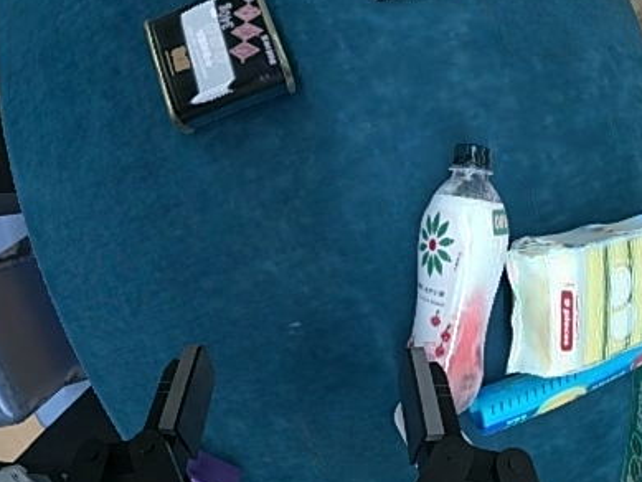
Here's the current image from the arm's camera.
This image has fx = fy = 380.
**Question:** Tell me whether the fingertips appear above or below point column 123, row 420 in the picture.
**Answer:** Above

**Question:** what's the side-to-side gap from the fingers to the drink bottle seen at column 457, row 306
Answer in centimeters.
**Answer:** 10.0 centimeters right

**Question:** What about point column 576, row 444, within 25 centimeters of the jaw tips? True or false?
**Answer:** False

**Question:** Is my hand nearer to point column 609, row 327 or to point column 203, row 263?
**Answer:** Point column 203, row 263

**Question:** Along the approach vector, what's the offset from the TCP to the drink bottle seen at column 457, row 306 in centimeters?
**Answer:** 9.7 centimeters

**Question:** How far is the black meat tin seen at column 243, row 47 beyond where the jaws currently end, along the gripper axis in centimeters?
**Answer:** 18.1 centimeters

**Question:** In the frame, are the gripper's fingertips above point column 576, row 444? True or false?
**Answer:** True

